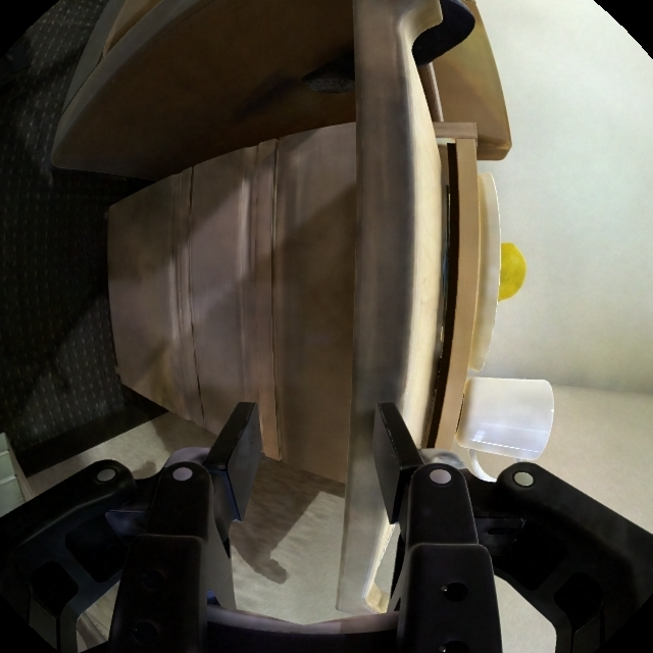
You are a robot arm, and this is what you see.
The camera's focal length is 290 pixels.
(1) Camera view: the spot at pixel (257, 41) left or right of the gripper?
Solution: left
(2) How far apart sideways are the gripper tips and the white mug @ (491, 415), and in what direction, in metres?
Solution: 0.168 to the right
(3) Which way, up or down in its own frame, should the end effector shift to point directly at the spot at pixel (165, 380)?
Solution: down
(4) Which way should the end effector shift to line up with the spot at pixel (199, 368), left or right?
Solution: left
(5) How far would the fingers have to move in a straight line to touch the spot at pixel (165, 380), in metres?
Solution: 0.426
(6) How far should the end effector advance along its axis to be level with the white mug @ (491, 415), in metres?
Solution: 0.134
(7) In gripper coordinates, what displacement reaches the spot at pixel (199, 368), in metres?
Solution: 0.175 to the left, 0.080 down, 0.268 forward
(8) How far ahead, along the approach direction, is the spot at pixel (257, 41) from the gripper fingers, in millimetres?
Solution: 129
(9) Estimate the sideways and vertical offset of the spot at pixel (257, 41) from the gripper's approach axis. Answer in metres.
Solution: 0.060 to the left, 0.278 up
